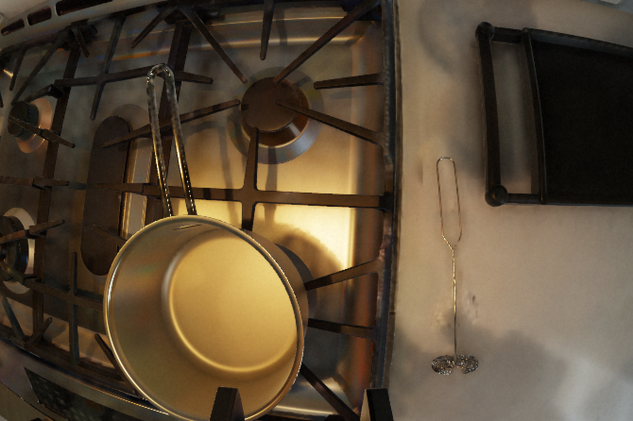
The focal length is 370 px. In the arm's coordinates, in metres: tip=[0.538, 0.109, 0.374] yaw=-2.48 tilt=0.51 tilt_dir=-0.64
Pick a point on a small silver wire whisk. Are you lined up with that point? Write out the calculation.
Small silver wire whisk: at (463, 363)
Spot straight below the gripper: (348, 292)
Gap right in the picture ≈ 0.122 m
Gap up in the picture ≈ -0.072 m
Picture right, in the arm's axes = (cos(yaw), sin(yaw)) = (cos(-2.48), sin(-2.48)) = (-0.789, -0.614)
Picture up, in the arm's axes = (-sin(yaw), cos(yaw)) = (0.614, -0.789)
Move = gap right × picture right + gap up × picture up = 0.122 × (-0.789, -0.614) + (-0.072) × (0.614, -0.789) = (-0.140, -0.018) m
New position = tip + move = (0.538, 0.109) + (-0.140, -0.018) = (0.398, 0.091) m
Distance to move = √((-0.140)² + (-0.018)²) = 0.141 m
Lined up (within 0.02 m)? 0.141 ≥ 0.02, so no
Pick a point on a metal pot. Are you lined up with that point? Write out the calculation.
Metal pot: at (179, 338)
Spot straight below the gripper: (348, 292)
Gap right in the picture ≈ -0.173 m
Gap up in the picture ≈ -0.049 m
Picture right, in the arm's axes = (cos(yaw), sin(yaw)) = (cos(-2.48), sin(-2.48)) = (-0.789, -0.614)
Picture up, in the arm's axes = (-sin(yaw), cos(yaw)) = (0.614, -0.789)
Move = gap right × picture right + gap up × picture up = -0.173 × (-0.789, -0.614) + (-0.049) × (0.614, -0.789) = (0.106, 0.145) m
New position = tip + move = (0.538, 0.109) + (0.106, 0.145) = (0.644, 0.254) m
Distance to move = √(0.106² + 0.145²) = 0.180 m
Lined up (within 0.02 m)? 0.180 ≥ 0.02, so no
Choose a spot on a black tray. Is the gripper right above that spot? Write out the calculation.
Black tray: at (599, 129)
Spot straight below the gripper: (348, 292)
Gap right in the picture ≈ 0.316 m
Gap up in the picture ≈ 0.175 m
Picture right, in the arm's axes = (cos(yaw), sin(yaw)) = (cos(-2.48), sin(-2.48)) = (-0.789, -0.614)
Picture up, in the arm's axes = (-sin(yaw), cos(yaw)) = (0.614, -0.789)
Move = gap right × picture right + gap up × picture up = 0.316 × (-0.789, -0.614) + 0.175 × (0.614, -0.789) = (-0.142, -0.332) m
New position = tip + move = (0.538, 0.109) + (-0.142, -0.332) = (0.396, -0.223) m
Distance to move = √((-0.142)² + (-0.332)²) = 0.361 m
Lined up (within 0.02 m)? 0.361 ≥ 0.02, so no
